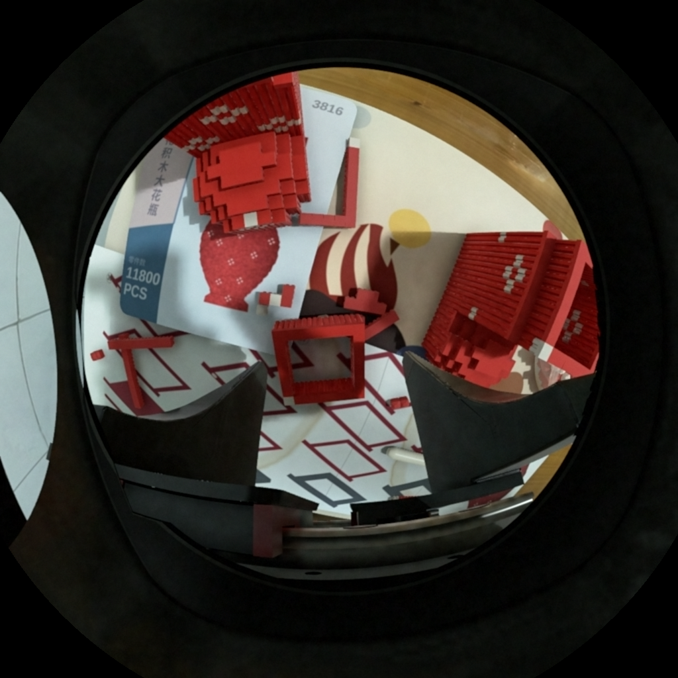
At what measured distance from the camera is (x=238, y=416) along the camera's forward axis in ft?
0.358

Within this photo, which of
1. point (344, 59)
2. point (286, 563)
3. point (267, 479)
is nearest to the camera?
point (344, 59)

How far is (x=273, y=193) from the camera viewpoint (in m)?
0.115

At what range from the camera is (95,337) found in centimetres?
17.4

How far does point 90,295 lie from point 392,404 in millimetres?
274

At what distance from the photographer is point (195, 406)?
0.087 m

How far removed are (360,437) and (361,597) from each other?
217 millimetres

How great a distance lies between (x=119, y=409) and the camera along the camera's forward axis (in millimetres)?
198

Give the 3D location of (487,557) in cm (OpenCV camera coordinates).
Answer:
(0.9, 1.3, 1.0)

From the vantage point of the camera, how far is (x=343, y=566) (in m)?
0.029

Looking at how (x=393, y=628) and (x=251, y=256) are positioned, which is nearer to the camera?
(x=393, y=628)

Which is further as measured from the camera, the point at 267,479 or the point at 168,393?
the point at 267,479

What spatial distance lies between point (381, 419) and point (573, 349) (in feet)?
0.494

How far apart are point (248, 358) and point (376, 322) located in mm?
94

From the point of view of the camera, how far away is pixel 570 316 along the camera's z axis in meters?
0.118

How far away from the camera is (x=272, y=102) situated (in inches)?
3.04

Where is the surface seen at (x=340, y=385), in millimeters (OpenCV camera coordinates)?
(1, 32, 186)
